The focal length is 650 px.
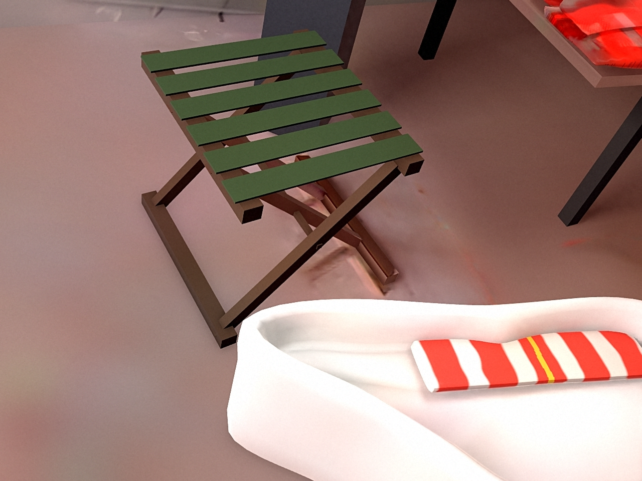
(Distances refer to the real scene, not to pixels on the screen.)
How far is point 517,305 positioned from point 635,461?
8.80 inches

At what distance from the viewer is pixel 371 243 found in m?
1.11

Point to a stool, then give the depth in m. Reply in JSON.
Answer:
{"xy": [236, 193], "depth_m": 0.733}

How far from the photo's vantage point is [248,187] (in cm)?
74.3

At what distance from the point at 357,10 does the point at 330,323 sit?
0.65 m

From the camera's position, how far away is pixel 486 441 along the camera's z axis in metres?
0.74

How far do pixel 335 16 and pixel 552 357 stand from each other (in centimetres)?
63.7

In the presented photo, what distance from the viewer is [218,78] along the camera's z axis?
86.4 cm

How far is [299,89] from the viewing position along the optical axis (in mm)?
886

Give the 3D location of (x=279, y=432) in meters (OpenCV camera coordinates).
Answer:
(-0.049, 0.224, 0.756)

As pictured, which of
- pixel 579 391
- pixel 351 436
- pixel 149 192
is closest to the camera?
pixel 351 436

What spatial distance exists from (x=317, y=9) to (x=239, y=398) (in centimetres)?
65.5

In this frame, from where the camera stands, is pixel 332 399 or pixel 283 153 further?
pixel 283 153

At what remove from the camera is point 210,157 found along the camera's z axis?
0.76 metres

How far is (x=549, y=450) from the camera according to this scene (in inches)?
29.40

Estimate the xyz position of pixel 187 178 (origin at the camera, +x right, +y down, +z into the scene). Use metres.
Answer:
(-0.219, -0.101, 1.057)

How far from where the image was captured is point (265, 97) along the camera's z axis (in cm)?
85.8

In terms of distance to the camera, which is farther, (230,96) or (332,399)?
(230,96)
